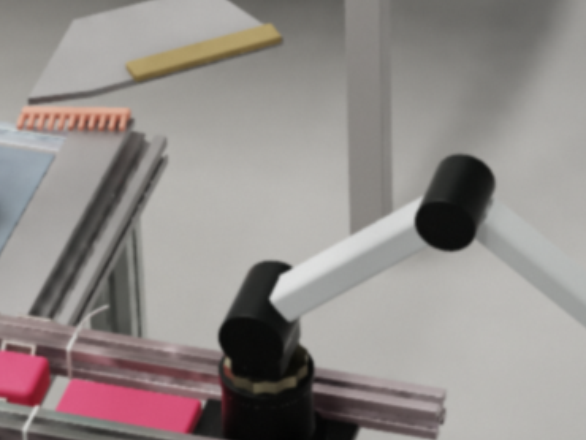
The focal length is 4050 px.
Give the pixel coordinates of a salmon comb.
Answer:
[79,113]

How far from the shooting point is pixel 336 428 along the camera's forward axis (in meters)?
3.17

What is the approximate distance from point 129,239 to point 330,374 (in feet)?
1.25

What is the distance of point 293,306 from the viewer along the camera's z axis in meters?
3.05

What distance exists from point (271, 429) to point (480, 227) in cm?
26.7

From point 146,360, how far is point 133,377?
0.02 metres

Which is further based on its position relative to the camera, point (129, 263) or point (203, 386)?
point (129, 263)

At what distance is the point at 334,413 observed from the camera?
3178 millimetres

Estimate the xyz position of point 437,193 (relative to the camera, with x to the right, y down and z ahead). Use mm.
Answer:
(105, -19, 2945)

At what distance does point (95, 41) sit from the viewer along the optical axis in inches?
141.35

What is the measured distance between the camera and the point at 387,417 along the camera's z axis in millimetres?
3174

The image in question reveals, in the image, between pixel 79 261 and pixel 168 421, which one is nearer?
pixel 168 421

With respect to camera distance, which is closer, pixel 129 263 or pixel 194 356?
pixel 194 356

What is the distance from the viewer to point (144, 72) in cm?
353.8

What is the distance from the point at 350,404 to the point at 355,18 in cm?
124.1

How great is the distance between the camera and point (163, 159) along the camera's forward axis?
3508 millimetres

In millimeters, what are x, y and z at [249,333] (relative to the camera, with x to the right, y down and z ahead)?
(-33, 85, 3056)

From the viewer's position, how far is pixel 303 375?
122.37 inches
